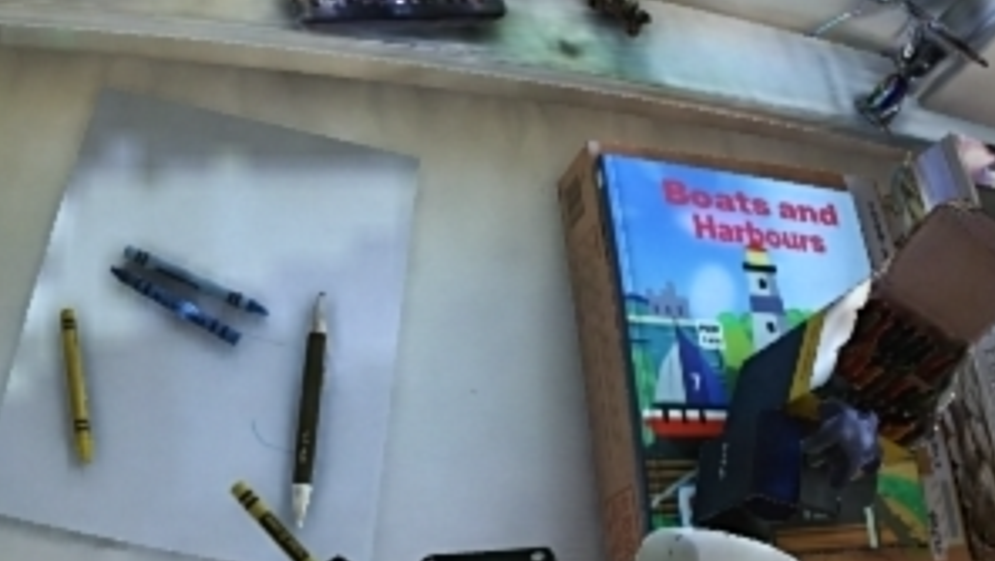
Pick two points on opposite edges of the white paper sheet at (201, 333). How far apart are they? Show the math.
True size: about 21.5 cm
Edges: (34, 296), (392, 376)
Size in the image = sqrt((392 - 34)^2 + (376 - 296)^2) = 367 px
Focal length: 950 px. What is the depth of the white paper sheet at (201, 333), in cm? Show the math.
Depth = focal length * true size / size in the image = 950 * 21.5 / 367 = 55.7 cm
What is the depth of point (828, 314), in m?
0.47
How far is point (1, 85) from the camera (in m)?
0.56
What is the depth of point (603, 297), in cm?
57.0
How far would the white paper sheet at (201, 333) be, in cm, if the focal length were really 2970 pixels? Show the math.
Depth = focal length * true size / size in the image = 2970 * 21.5 / 367 = 174.0 cm
